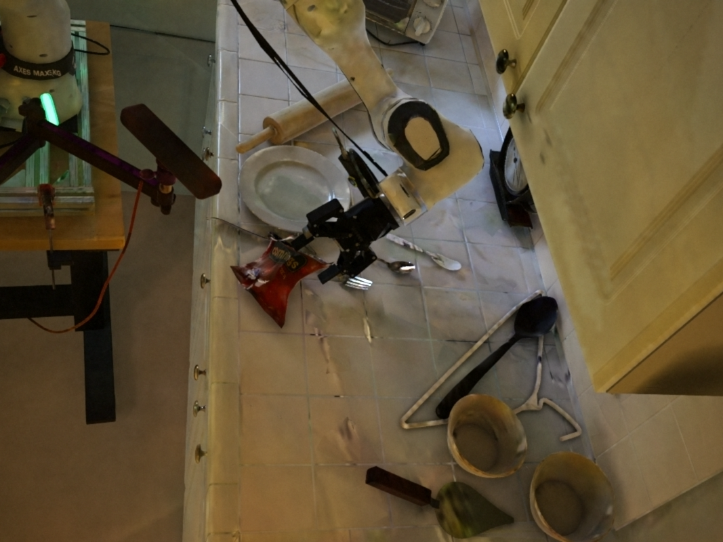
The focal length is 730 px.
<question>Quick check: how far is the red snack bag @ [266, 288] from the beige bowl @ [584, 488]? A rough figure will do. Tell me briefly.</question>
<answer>Straight line: 24 inches.</answer>
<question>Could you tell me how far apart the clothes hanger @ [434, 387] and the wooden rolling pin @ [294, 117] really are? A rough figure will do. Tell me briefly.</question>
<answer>approx 23 inches</answer>
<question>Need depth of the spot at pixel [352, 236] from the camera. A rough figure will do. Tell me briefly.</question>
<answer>Approximately 48 inches.</answer>
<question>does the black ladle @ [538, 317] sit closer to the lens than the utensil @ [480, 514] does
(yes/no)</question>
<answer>no</answer>
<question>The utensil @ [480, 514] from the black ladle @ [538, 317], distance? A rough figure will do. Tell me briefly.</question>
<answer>Best guess: 16 inches.</answer>
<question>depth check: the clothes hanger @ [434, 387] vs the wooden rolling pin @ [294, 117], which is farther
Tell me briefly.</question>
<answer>The wooden rolling pin is the farther one.</answer>
